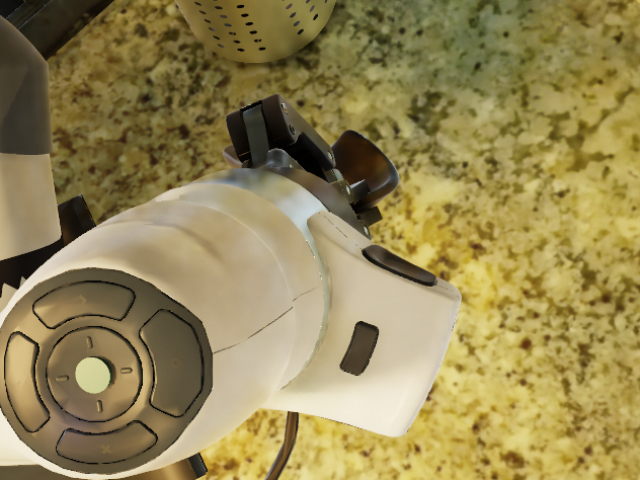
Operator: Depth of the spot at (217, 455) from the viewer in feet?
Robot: 4.8 ft
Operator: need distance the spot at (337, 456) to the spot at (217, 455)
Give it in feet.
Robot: 0.3 ft
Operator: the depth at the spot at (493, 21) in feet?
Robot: 5.0 ft
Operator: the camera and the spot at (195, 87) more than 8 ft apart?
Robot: No
